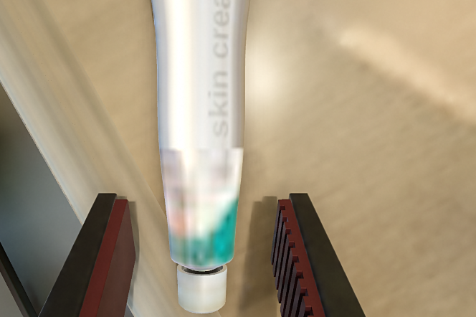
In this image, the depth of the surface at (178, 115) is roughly 10.9cm.
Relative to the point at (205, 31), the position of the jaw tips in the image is lower.
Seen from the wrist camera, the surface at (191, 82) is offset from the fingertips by 0.3cm left.
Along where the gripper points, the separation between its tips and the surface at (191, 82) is 2.9cm.
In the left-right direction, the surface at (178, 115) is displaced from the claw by 0.7cm left.
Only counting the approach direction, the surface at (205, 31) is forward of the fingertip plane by 3.9cm.
